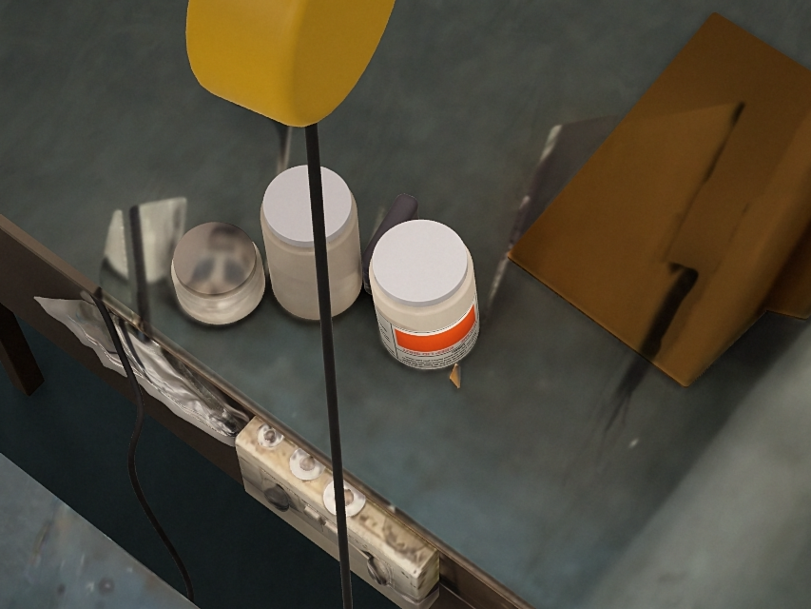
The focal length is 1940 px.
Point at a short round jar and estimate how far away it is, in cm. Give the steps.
Pixel: (201, 280)
Opposite edges: (204, 223), (231, 322)
Size in pixels = √((231 - 204)² + (322 - 223)²) = 103 px
Real size ≈ 9.3 cm
Depth = focal length · real size / size in pixels = 1940 · 9.3 / 103 = 175.2 cm
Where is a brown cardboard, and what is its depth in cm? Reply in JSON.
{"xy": [738, 217], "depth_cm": 182.4}
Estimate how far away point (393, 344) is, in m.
1.728
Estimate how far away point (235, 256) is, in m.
1.738
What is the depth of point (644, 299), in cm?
178.3
